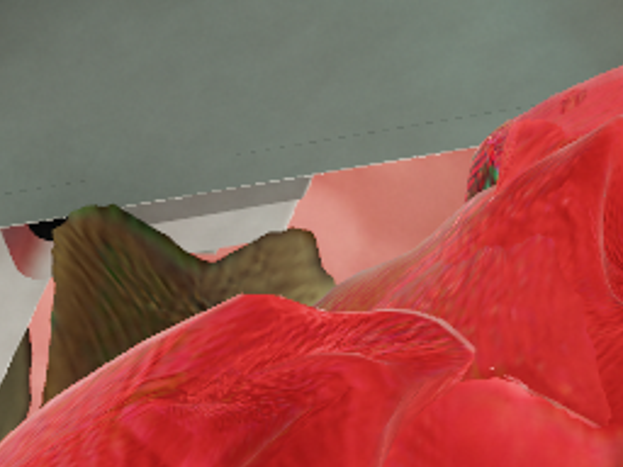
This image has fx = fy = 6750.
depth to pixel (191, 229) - 24.3 inches
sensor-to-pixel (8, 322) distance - 24.9 inches
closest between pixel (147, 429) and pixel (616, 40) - Pixel (147, 429)
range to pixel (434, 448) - 19.4 inches
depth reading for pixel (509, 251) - 19.6 inches
